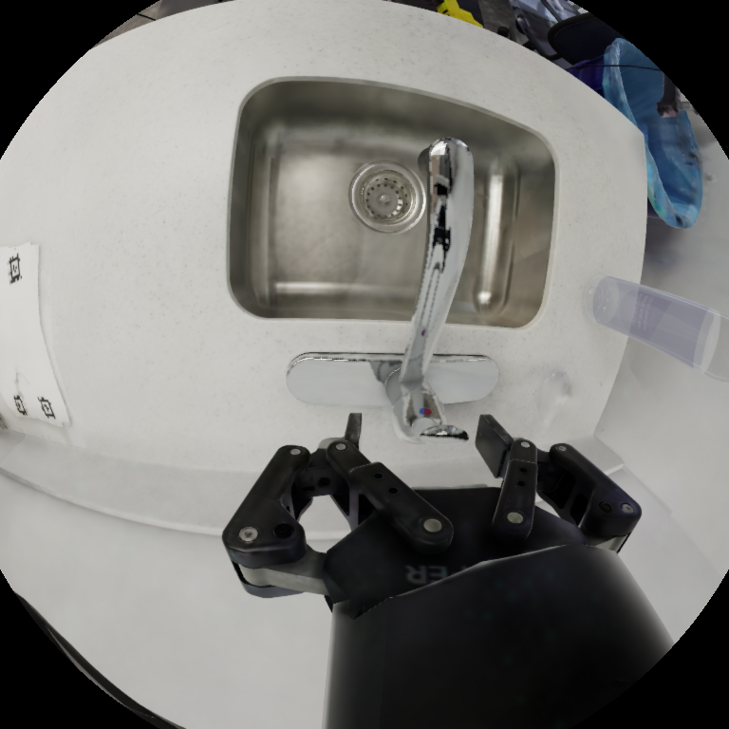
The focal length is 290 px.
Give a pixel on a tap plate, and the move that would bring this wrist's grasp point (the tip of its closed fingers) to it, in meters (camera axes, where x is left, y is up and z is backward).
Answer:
[352,382], offset (0.045, 0.016, -0.130)

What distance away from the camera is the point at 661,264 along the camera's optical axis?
19.82 inches

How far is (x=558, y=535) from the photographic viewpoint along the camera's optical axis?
63 mm

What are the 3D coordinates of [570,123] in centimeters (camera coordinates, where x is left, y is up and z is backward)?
(-27.9, 32.7, -22.0)

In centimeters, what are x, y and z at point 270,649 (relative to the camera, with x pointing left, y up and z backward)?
(8.0, -24.3, -14.9)

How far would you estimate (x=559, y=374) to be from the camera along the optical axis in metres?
0.367

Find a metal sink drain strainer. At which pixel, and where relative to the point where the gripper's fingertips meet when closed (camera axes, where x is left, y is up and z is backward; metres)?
[388,204], offset (-0.006, 0.289, -0.241)

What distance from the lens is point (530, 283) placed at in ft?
1.168

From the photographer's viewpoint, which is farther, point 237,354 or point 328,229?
point 328,229

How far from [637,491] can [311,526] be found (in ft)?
1.747

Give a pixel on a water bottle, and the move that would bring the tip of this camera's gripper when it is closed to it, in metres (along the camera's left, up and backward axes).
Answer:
(657, 308), offset (-0.297, 0.097, -0.031)

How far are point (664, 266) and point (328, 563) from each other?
1067 mm

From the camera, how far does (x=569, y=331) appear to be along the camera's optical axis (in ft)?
1.117

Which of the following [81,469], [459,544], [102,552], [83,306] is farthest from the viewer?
[81,469]

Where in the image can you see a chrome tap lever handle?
[409,414]

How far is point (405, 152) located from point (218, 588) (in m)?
0.596

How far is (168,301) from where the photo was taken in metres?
0.250

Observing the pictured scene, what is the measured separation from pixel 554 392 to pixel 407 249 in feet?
1.047

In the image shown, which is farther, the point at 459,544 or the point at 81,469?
the point at 81,469

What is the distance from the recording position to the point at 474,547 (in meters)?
0.065

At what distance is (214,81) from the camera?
0.535 feet
